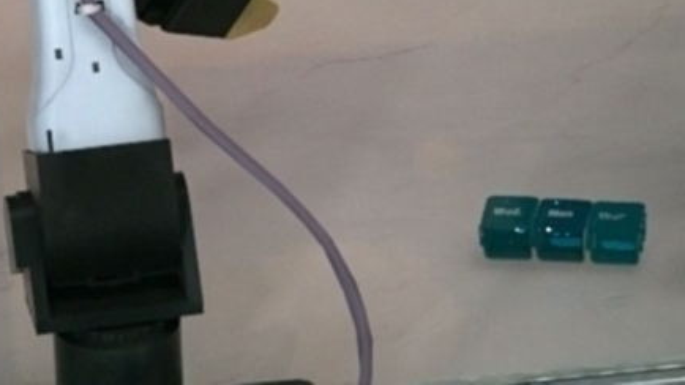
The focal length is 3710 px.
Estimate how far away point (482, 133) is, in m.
2.178
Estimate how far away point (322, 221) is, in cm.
208.2
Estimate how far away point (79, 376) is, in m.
1.786
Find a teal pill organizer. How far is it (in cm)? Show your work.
Position in the image: (624, 245)
Edges: (478, 226), (646, 234)
Apparent size = √((646 − 478)² + (234 − 226)²) = 168 px
True size ≈ 9.0 cm
Distance = focal length × true size ÷ apparent size = 3710 × 9.0 ÷ 168 = 198.8 cm
